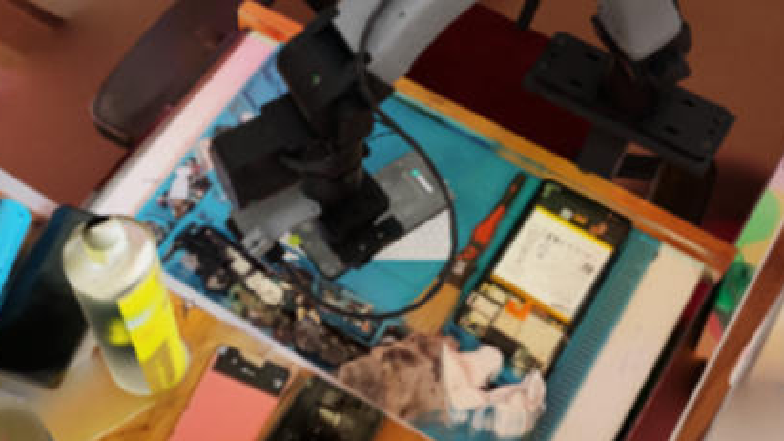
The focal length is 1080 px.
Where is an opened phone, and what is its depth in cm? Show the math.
Location: (578, 239)
Edges: (497, 250), (582, 305)
Apparent size = √((582 - 497)² + (305 - 250)²) = 101 px
Actual size ≈ 9.7 cm
Depth = focal length × actual size / apparent size = 1080 × 9.7 / 101 = 103.7 cm
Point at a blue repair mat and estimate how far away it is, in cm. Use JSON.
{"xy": [636, 256], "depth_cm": 107.5}
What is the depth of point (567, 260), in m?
1.066
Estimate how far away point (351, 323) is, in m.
1.050
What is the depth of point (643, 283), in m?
1.066
